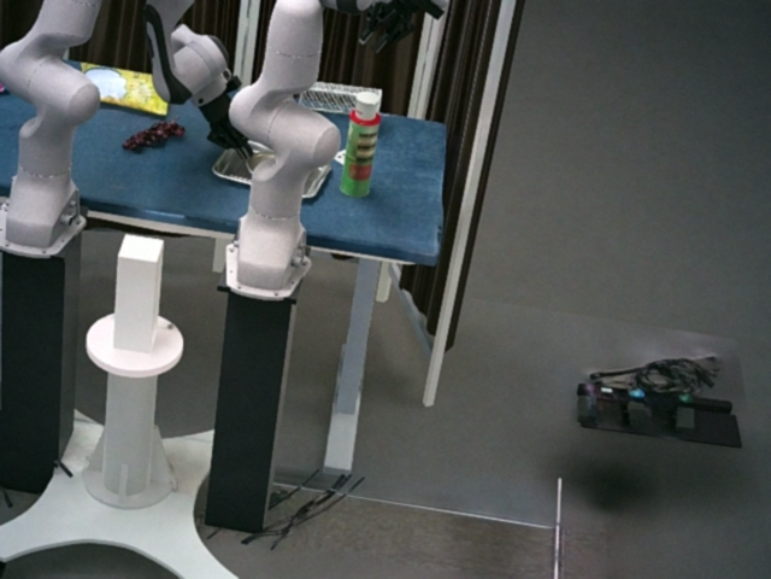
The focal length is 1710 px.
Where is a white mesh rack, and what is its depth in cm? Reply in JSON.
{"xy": [351, 95], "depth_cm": 422.3}
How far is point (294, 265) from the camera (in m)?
3.65
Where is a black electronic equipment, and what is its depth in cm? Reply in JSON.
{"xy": [610, 410], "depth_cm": 467.6}
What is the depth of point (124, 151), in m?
4.01
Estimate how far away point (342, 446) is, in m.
4.37
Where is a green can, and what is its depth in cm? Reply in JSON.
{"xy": [358, 155], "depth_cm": 391.9}
